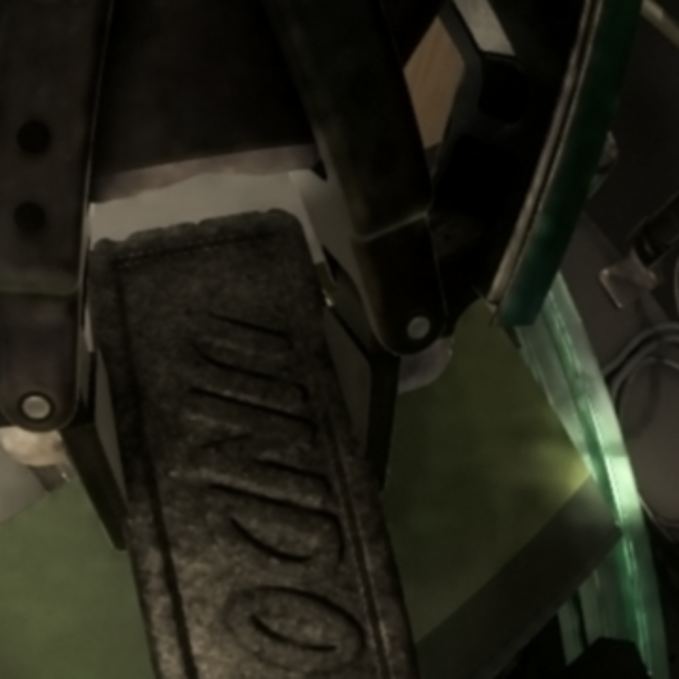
[INFO] pixel (574, 604) vs pixel (523, 93) nearer: pixel (523, 93)
[INFO] pixel (121, 251)–the dark grey block at (207, 339) distance: 0.03 m
[INFO] depth at the dark grey block at (207, 339): 0.10 m
[INFO] distance from camera to pixel (318, 437): 0.10 m
[INFO] lens-to-pixel (119, 672) distance: 0.12 m
[INFO] distance from pixel (476, 204) to pixel (574, 604): 0.21 m
